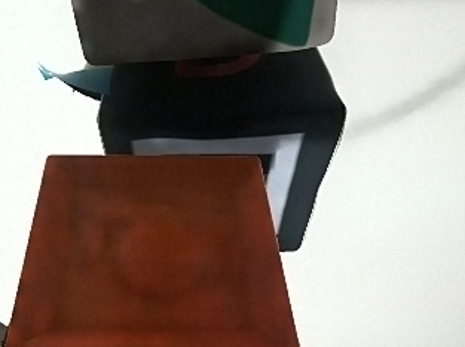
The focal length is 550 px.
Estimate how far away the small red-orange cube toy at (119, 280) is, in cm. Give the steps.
Real size ≈ 5.2 cm
Opposite edges: (19, 280), (284, 280)
Size in the image = 284 - 19 = 265 px
Distance from the camera = focal length · real size / size in the image = 550 · 5.2 / 265 = 10.8 cm
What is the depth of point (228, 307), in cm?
10.8
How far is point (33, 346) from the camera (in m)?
0.098
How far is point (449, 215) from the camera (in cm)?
33.3
